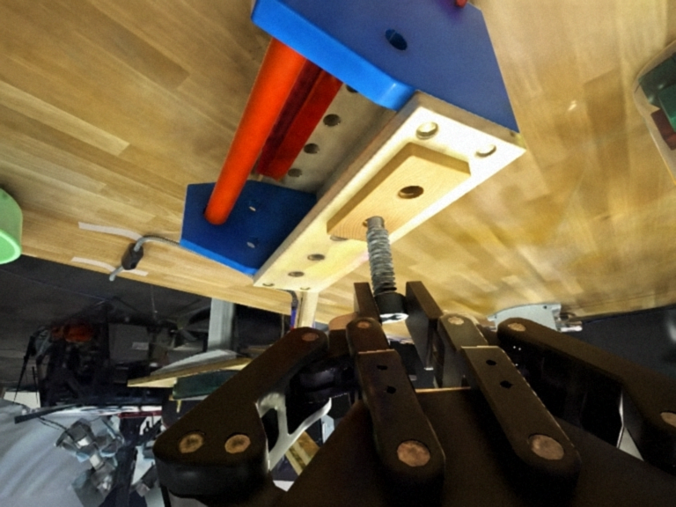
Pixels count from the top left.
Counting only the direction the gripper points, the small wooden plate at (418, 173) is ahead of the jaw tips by 3.1 cm.
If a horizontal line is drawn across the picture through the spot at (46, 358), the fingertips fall above it.
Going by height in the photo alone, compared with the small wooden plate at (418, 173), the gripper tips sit lower.
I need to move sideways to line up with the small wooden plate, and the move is 1.9 cm right.
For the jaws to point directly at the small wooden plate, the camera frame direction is up.
